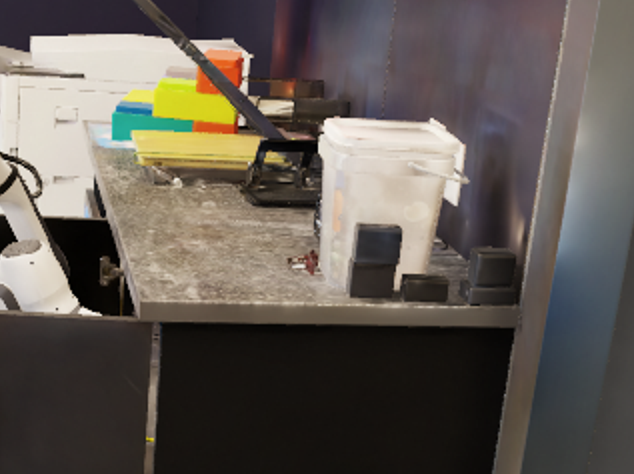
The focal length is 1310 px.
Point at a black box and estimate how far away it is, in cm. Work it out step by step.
Position in the image: (363, 285)
Opposite edges: (346, 276), (393, 282)
Span in pixels = sqrt((393 - 346)^2 + (282 - 276)^2) = 47 px
Actual span ≈ 7.7 cm
Depth = focal length * actual span / span in pixels = 1310 * 7.7 / 47 = 214.6 cm
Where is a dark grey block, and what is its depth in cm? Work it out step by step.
Position in the image: (489, 275)
Opposite edges: (487, 248), (487, 306)
Span in pixels = 306 - 248 = 58 px
Actual span ≈ 9.3 cm
Depth = focal length * actual span / span in pixels = 1310 * 9.3 / 58 = 210.1 cm
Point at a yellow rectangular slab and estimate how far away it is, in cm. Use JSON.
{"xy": [175, 165], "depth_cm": 273.0}
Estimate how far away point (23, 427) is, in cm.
208.4
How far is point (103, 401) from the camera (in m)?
2.077
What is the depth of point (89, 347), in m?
2.045
